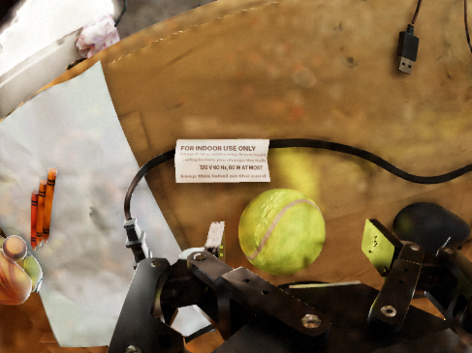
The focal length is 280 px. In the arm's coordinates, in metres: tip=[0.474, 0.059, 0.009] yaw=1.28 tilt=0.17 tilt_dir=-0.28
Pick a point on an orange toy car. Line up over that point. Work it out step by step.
Orange toy car: pixel (17, 272)
Spot straight below the gripper: (282, 193)
Error right in the image ≈ -0.272 m
Error up in the image ≈ -0.073 m
Image right, in the arm's axes = (cos(yaw), sin(yaw)) = (cos(1.28), sin(1.28)) = (0.287, 0.958)
Image up, in the arm's axes = (-sin(yaw), cos(yaw)) = (-0.958, 0.287)
Move = error right × image right + error up × image up = -0.272 × (0.287, 0.958) + (-0.073) × (-0.958, 0.287) = (-0.008, -0.282) m
New position = tip + move = (0.474, 0.059) + (-0.008, -0.282) = (0.466, -0.223) m
Length of the move = √((-0.008)² + (-0.282)²) = 0.282 m
Already lined up (within 0.02 m)? 0.282 ≥ 0.02, so no
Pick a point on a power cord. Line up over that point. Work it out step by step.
Power cord: pixel (187, 160)
Spot straight below the gripper: (282, 193)
Error right in the image ≈ -0.066 m
Error up in the image ≈ 0.037 m
Image right, in the arm's axes = (cos(yaw), sin(yaw)) = (cos(1.28), sin(1.28)) = (0.287, 0.958)
Image up, in the arm's axes = (-sin(yaw), cos(yaw)) = (-0.958, 0.287)
Move = error right × image right + error up × image up = -0.066 × (0.287, 0.958) + 0.037 × (-0.958, 0.287) = (-0.054, -0.053) m
New position = tip + move = (0.474, 0.059) + (-0.054, -0.053) = (0.420, 0.006) m
Length of the move = √((-0.054)² + (-0.053)²) = 0.076 m
Already lined up (within 0.02 m)? 0.076 ≥ 0.02, so no
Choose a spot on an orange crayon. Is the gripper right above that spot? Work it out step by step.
Orange crayon: pixel (51, 176)
Spot straight below the gripper: (282, 193)
Error right in the image ≈ -0.193 m
Error up in the image ≈ 0.023 m
Image right, in the arm's axes = (cos(yaw), sin(yaw)) = (cos(1.28), sin(1.28)) = (0.287, 0.958)
Image up, in the arm's axes = (-sin(yaw), cos(yaw)) = (-0.958, 0.287)
Move = error right × image right + error up × image up = -0.193 × (0.287, 0.958) + 0.023 × (-0.958, 0.287) = (-0.077, -0.178) m
New position = tip + move = (0.474, 0.059) + (-0.077, -0.178) = (0.397, -0.119) m
Length of the move = √((-0.077)² + (-0.178)²) = 0.194 m
Lined up (within 0.02 m)? 0.194 ≥ 0.02, so no
